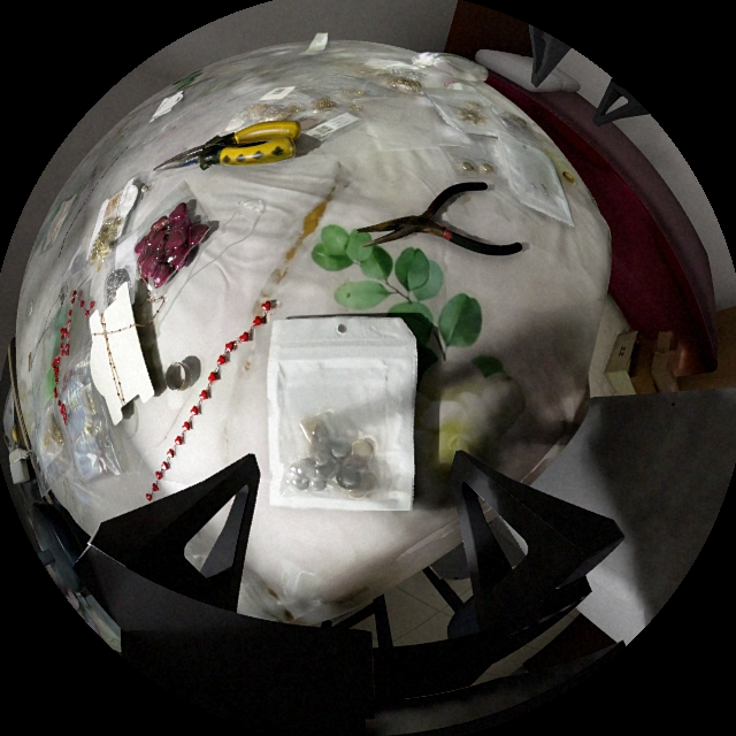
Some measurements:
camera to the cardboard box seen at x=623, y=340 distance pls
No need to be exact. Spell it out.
ninety-two centimetres

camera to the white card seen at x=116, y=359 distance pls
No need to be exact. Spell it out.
twelve centimetres

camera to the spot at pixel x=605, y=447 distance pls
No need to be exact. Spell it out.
sixteen centimetres

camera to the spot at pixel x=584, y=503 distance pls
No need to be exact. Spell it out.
thirteen centimetres

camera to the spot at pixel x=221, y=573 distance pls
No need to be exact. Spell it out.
seven centimetres

